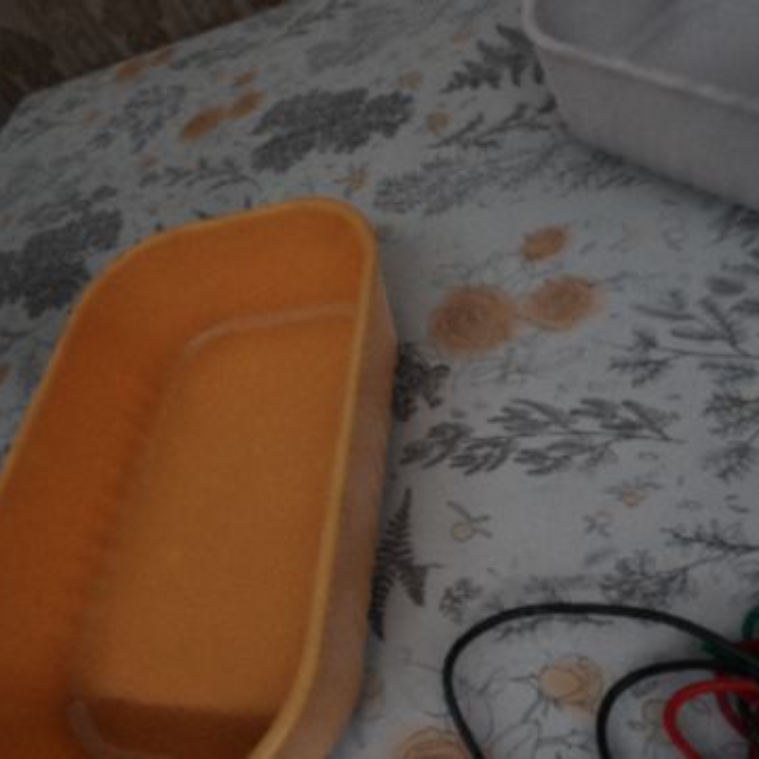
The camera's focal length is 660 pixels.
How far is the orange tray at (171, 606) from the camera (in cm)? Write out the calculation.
Physical size ≈ 16.5 cm
Edge pixels: (2, 464), (381, 505)
Apparent size = √((381 - 2)² + (505 - 464)²) = 381 px
Distance = focal length × physical size / apparent size = 660 × 16.5 / 381 = 28.6 cm
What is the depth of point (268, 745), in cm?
17.6
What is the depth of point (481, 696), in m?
0.23
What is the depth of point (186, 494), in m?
0.32
